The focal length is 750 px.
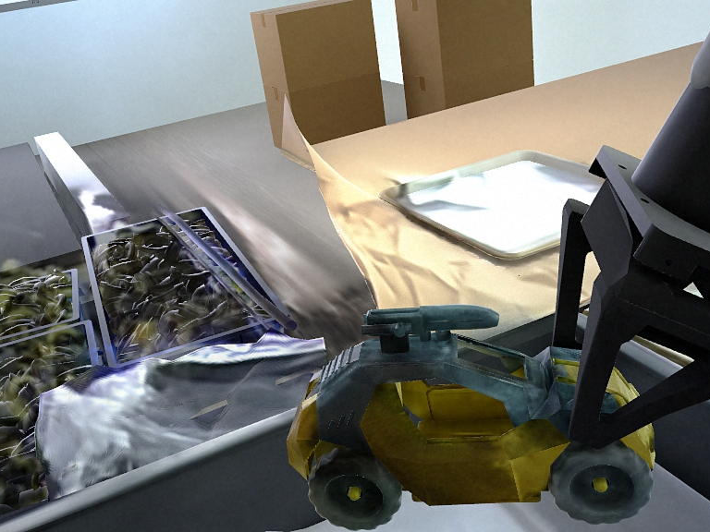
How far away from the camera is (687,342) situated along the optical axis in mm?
275

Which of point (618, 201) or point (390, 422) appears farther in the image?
point (390, 422)

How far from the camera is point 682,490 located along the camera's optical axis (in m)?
0.470

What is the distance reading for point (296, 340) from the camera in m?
1.074

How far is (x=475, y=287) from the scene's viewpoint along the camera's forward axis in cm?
79.6

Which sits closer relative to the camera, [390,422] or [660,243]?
[660,243]

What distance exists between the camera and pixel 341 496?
13.86 inches

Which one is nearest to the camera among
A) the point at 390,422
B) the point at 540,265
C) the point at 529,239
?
the point at 390,422

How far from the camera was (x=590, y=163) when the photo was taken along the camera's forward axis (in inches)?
46.45

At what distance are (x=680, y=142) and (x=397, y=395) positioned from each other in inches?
6.07

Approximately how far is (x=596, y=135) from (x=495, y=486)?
1.093 metres

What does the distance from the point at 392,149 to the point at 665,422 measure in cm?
97.7

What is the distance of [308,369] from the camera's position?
3.405ft

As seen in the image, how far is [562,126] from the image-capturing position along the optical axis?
1.389m

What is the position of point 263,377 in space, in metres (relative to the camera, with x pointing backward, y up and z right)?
(-1.019, -0.151, -0.125)

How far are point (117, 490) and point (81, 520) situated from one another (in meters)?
0.026

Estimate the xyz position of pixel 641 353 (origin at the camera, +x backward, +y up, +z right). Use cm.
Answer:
(-51.6, -6.0, 19.7)

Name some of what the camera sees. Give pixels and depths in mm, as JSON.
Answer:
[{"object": "blue grey toy gun", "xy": [447, 319], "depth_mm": 329}]
